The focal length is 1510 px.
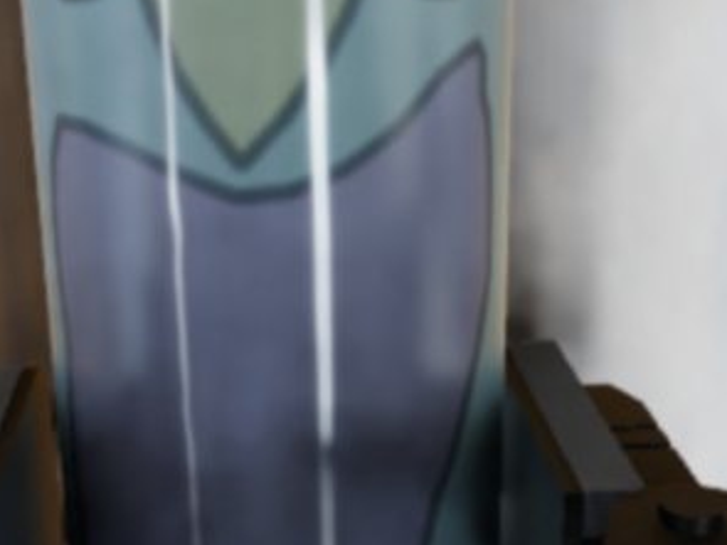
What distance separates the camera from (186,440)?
4.92 inches

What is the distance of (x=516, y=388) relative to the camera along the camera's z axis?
0.459ft

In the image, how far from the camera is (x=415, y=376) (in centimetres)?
12.6

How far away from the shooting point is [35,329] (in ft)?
0.52

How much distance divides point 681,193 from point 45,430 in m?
0.07

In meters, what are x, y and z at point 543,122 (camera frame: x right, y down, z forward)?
(0.019, -0.016, 0.158)

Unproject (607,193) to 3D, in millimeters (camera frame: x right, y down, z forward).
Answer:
(26, -8, 161)

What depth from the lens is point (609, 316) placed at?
166mm

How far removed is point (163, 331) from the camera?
0.12 m

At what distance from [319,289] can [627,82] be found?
0.05m

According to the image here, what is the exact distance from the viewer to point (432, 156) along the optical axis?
4.78 inches

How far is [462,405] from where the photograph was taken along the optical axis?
0.430 feet

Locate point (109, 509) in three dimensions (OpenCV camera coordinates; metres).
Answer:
(-0.022, 0.021, 0.132)

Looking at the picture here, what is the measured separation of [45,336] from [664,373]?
6.8 centimetres

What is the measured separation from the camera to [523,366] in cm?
14.5
